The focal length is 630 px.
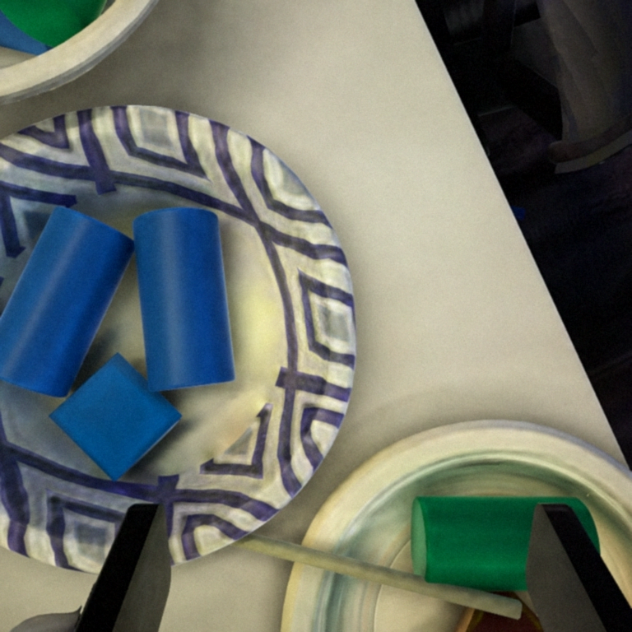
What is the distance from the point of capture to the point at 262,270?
23.6 centimetres

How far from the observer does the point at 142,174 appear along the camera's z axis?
0.727ft

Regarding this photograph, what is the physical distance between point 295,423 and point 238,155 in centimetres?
9.0

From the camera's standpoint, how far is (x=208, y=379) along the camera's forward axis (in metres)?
0.21

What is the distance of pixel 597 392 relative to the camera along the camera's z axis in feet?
3.34

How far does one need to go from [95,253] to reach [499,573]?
17.1cm

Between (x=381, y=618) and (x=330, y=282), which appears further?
(x=381, y=618)

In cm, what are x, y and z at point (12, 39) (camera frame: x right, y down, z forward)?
(-11.0, -10.1, 23.0)

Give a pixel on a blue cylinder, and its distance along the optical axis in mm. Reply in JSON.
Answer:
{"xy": [67, 301], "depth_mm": 206}

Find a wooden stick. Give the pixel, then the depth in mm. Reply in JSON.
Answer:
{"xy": [357, 565], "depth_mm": 212}

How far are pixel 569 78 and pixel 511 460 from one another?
1.019ft

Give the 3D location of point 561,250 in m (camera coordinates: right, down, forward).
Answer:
(0.404, -0.108, 1.038)

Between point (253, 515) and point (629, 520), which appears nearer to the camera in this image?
point (253, 515)

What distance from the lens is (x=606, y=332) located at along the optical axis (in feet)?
3.38

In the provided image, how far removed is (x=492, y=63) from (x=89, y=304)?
0.60 metres

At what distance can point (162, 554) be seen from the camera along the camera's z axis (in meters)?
0.13

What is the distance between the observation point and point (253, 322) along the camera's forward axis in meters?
0.24

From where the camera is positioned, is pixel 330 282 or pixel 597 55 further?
pixel 597 55

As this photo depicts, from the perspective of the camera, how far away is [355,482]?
0.22m

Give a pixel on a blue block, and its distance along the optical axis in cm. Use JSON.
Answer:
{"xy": [183, 269], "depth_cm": 20.9}
